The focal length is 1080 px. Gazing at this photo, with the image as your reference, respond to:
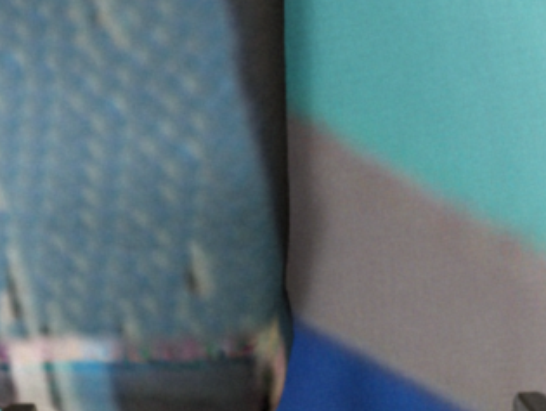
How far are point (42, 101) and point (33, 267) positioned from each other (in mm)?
31

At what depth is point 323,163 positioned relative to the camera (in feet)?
0.645

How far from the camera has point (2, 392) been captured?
7.83 inches

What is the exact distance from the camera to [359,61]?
0.186 m

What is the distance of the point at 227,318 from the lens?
186 millimetres

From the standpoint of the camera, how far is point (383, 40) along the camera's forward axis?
183 mm

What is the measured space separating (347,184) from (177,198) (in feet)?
0.115

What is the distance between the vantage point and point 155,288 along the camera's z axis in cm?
18.8

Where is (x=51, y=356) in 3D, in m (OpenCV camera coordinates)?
(-0.040, 0.027, 0.195)

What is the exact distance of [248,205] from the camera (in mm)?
178

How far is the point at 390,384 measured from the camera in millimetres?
219

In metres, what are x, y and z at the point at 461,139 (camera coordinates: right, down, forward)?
(0.033, -0.012, 0.190)

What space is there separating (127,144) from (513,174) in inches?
2.67

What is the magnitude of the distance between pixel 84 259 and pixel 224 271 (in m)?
0.026

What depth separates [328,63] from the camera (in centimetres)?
18.7

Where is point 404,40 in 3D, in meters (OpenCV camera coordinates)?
(0.022, -0.028, 0.183)

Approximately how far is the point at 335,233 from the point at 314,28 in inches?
1.60

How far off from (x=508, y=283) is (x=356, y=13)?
5.9cm
